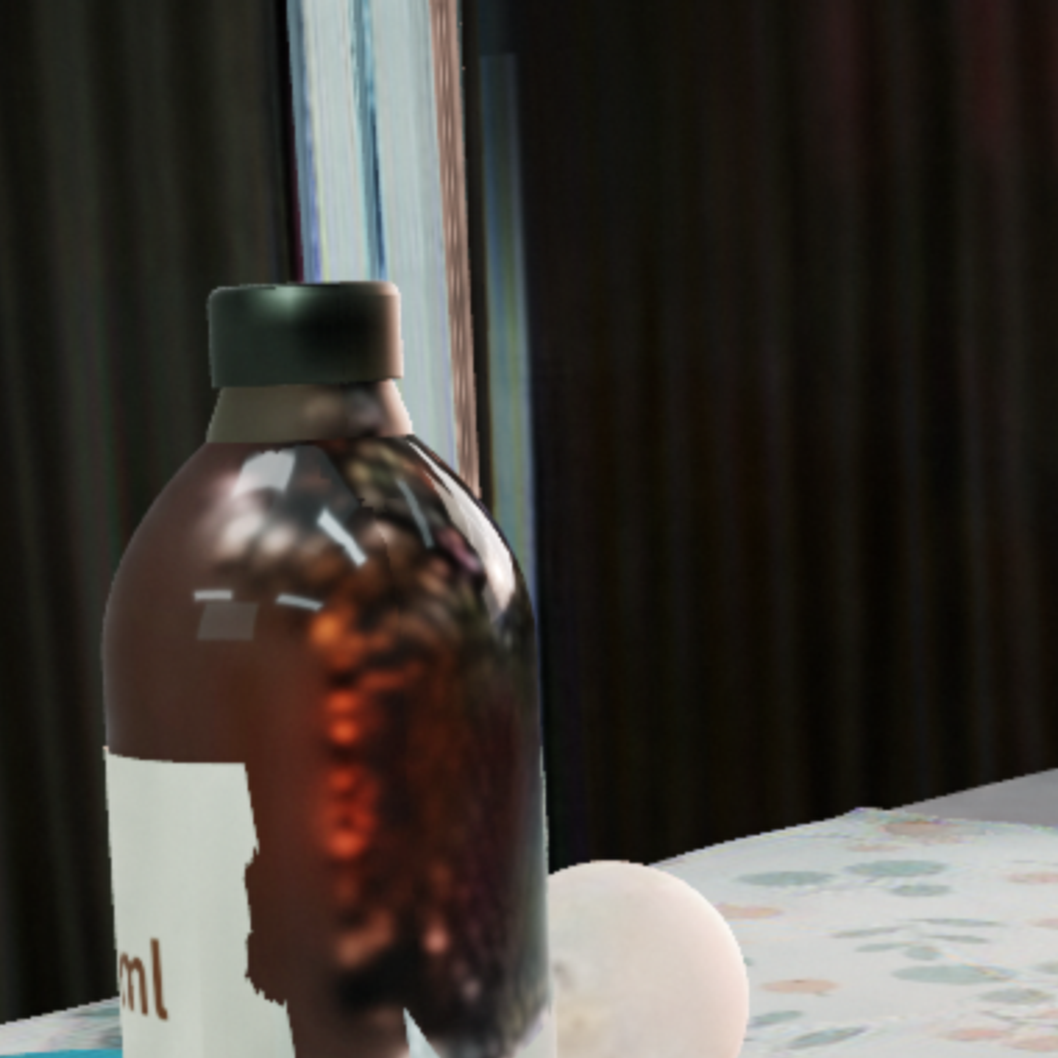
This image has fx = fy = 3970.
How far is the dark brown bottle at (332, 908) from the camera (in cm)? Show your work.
Real span ≈ 6.3 cm
Endpoints: (114, 918), (548, 899)
Apparent span = √((548 - 114)² + (918 - 899)²) = 434 px
Distance = focal length · real span / apparent span = 3970 · 6.3 / 434 = 57.6 cm
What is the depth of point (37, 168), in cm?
123.4
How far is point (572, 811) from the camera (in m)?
1.74
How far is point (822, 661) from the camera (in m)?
1.67
